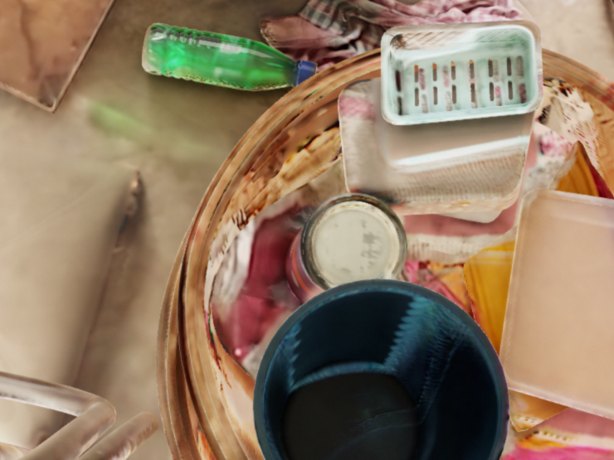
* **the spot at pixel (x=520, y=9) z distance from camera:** 140.1 cm
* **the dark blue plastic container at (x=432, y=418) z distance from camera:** 117.5 cm
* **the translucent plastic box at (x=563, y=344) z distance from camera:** 113.8 cm
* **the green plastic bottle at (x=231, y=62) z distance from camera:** 134.6 cm
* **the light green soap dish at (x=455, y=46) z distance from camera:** 118.1 cm
